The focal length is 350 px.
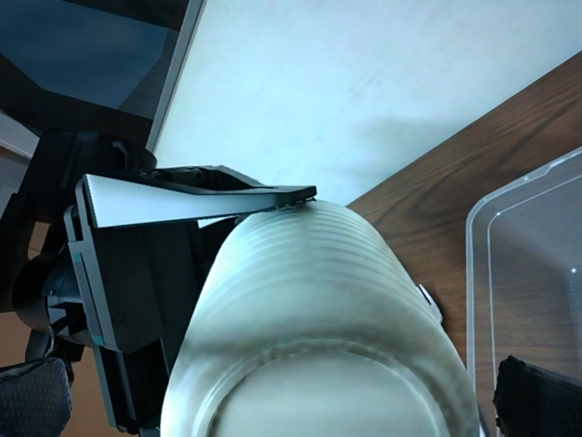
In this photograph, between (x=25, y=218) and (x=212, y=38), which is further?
(x=212, y=38)

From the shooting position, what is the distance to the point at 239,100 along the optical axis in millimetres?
536

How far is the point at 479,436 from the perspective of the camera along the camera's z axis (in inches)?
2.32

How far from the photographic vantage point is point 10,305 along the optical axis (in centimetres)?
22.2

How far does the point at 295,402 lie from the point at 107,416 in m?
0.14

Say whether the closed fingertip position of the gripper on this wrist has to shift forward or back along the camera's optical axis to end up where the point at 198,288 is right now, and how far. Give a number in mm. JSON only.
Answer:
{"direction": "forward", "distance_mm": 99}

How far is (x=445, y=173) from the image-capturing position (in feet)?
1.51

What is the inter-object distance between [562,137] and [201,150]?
0.54 metres

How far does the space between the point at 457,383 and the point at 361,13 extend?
1.396 ft

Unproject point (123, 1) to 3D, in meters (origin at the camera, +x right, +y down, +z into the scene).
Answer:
(-0.237, -0.306, 0.491)

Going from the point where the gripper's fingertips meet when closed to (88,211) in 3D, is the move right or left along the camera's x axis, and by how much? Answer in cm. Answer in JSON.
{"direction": "left", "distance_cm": 7.7}

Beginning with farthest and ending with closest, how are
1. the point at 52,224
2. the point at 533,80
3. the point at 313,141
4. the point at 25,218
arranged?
the point at 313,141 → the point at 533,80 → the point at 52,224 → the point at 25,218

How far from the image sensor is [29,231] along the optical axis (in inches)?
8.98

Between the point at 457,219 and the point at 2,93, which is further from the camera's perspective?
the point at 2,93

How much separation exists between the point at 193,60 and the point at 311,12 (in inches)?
7.46

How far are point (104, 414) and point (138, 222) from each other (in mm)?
784

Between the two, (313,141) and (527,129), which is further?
(313,141)

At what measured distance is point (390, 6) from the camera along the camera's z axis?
37.8 cm

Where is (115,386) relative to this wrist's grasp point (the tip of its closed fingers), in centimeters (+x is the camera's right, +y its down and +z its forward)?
(-7.5, 3.6, 7.6)

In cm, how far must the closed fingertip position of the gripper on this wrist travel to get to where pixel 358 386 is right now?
2.5

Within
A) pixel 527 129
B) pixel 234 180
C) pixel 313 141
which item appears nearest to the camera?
pixel 234 180

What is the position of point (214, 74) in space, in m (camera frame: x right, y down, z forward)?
(-0.112, -0.210, 0.509)

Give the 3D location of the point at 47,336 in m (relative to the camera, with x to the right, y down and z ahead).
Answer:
(-0.144, 0.070, 0.206)

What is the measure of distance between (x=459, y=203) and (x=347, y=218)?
0.35m

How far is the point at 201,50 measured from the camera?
48.3cm

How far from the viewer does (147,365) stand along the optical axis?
0.537 ft

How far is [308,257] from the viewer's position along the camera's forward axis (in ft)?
0.23
